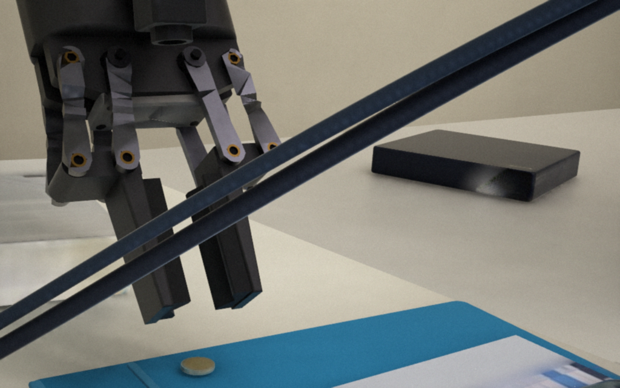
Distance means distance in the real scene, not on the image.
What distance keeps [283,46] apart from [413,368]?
110.3 cm

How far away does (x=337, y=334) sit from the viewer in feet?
1.384

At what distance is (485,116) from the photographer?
71.72 inches

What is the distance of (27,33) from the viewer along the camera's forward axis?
1.236ft

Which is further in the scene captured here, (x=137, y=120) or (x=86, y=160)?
(x=137, y=120)

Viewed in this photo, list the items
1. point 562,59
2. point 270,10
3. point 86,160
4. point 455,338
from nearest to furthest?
1. point 86,160
2. point 455,338
3. point 270,10
4. point 562,59

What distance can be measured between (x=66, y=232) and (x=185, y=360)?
11.7 centimetres

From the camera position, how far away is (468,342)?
42.2 cm

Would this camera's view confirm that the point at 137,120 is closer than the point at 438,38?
Yes

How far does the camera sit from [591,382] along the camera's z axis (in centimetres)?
37.8

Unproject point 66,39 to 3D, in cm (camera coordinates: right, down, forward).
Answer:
(-10.2, -6.4, 36.9)

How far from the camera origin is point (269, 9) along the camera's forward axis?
140.0 centimetres

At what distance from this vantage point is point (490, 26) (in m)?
1.768

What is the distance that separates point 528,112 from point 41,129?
1.106 metres

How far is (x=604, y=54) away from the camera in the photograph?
6.768 ft

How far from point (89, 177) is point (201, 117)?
7.2 cm

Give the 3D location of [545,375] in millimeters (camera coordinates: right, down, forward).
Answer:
(102, 78, 382)

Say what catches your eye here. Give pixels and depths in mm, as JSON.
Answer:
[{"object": "black power bank", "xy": [498, 170], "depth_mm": 731}, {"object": "black desk stand", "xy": [418, 96], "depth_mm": 226}, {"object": "small round disc", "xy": [192, 364], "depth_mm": 373}]
